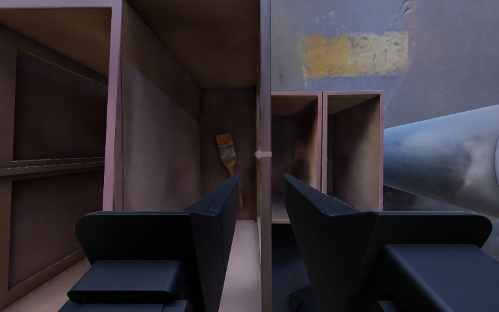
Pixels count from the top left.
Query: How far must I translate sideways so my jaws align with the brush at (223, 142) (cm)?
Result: left 5.8 centimetres
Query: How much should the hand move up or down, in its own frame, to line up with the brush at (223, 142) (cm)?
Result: down 2.6 centimetres
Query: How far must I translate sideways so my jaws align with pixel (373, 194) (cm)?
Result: right 25.1 centimetres
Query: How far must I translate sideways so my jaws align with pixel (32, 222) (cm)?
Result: left 24.1 centimetres
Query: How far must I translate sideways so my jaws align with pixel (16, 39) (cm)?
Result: left 22.3 centimetres
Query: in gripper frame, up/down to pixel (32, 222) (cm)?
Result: down 7.1 centimetres
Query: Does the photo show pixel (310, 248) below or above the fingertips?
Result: below
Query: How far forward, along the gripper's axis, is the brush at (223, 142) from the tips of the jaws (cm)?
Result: roughly 19.0 centimetres
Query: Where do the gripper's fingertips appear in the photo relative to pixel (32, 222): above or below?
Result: above
